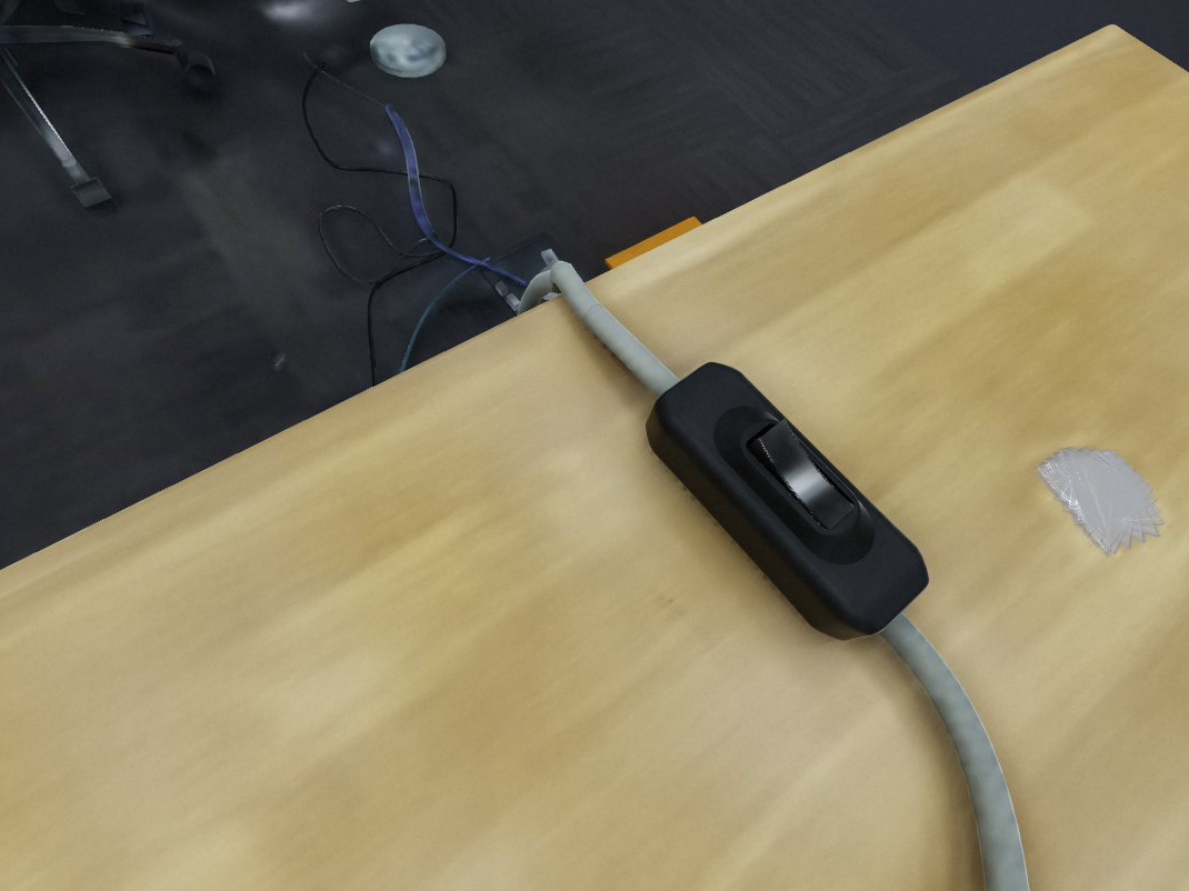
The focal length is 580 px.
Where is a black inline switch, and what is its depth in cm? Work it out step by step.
Position in the image: (761, 484)
Edge pixels: (667, 390), (895, 618)
Span in pixels = sqrt((895 - 667)**2 + (618 - 390)**2) = 322 px
True span ~ 6.0 cm
Distance from the camera = focal length * true span / span in pixels = 580 * 6.0 / 322 = 10.8 cm
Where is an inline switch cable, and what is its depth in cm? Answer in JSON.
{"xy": [657, 378], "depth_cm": 13.0}
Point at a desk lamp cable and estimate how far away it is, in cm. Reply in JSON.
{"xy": [962, 732], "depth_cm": 10.6}
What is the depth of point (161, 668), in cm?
10.8
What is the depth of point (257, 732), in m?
0.105
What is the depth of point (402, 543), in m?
0.121
